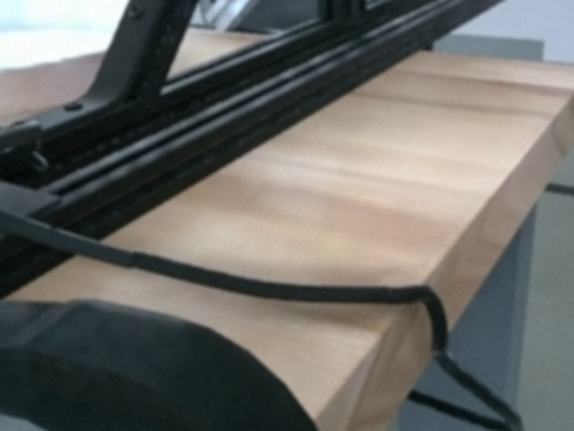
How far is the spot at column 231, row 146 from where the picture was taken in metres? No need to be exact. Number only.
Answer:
0.35
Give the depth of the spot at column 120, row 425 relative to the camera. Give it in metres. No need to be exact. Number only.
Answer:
0.14
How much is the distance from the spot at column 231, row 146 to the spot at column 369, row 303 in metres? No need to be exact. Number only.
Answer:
0.14
